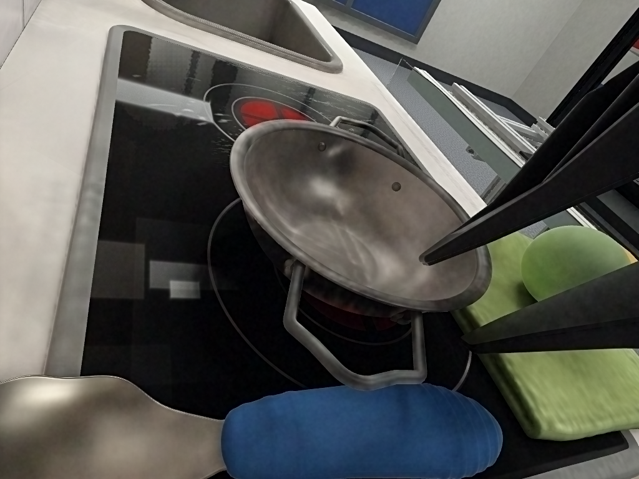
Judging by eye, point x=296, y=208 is 16.7 centimetres from the camera.
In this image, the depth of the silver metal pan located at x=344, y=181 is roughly 18.1 centimetres.
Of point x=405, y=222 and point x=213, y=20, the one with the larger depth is point x=213, y=20.
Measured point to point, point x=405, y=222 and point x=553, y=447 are 9.6 centimetres apart.
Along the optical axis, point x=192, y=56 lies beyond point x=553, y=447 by 11.7 centimetres.
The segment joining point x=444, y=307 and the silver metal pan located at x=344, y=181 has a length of 8.6 centimetres.
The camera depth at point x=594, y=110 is 12.2 centimetres.
